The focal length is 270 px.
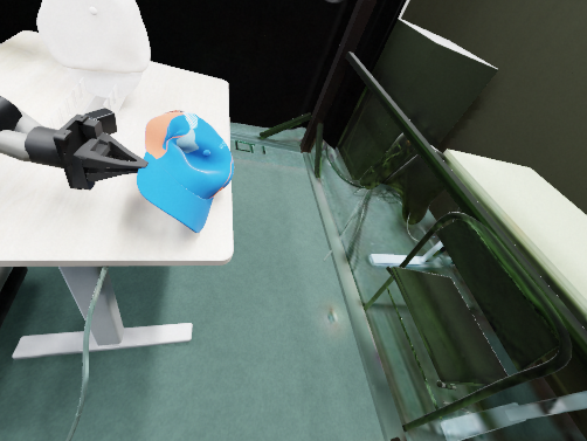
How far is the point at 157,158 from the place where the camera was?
44.6cm

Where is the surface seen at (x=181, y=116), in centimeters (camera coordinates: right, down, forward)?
(-24.4, -20.2, 48.7)

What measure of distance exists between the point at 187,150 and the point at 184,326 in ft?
2.586

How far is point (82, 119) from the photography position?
1.227ft

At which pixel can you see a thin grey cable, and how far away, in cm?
(78, 410), 46.8 cm

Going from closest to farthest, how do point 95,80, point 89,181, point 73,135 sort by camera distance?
point 73,135
point 89,181
point 95,80

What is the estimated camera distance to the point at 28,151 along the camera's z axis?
14.16 inches

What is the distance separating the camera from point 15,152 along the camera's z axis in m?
0.354

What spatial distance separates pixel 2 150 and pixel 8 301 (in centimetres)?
79.8

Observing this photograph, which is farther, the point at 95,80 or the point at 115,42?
the point at 95,80

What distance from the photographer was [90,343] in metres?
0.908

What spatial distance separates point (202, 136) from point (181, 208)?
176mm

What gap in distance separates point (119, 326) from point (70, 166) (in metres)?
0.699

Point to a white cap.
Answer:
[104, 33]

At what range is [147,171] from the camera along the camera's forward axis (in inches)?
16.47

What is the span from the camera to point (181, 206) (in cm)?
43.5

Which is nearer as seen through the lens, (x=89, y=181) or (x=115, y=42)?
(x=89, y=181)

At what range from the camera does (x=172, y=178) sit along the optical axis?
17.43 inches

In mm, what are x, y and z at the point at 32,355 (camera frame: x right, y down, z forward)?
(-852, 403, 842)
